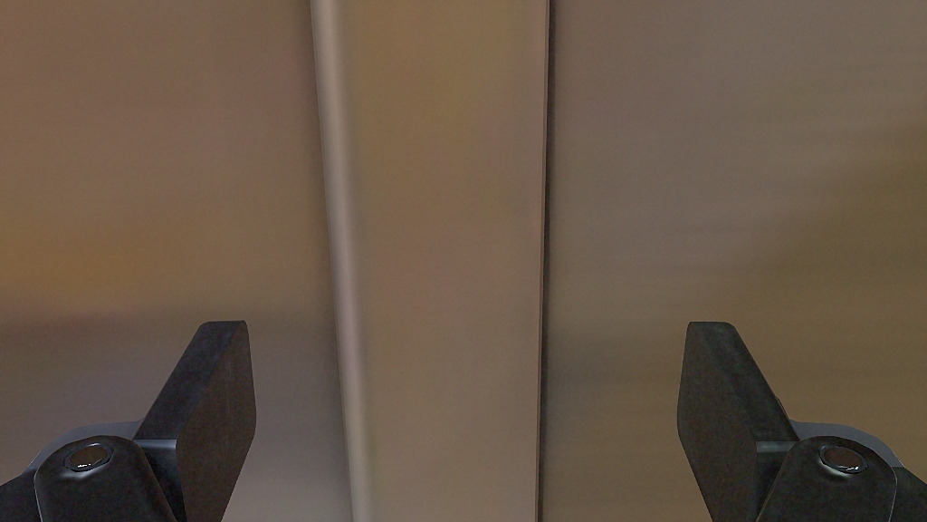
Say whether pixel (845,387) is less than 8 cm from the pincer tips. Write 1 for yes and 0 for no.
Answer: 0
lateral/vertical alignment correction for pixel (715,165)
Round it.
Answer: 6 cm to the right, 1 cm up.
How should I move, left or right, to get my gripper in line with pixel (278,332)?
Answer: Left.
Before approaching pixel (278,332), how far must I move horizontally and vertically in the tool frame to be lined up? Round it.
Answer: 5 cm to the left, 3 cm down.
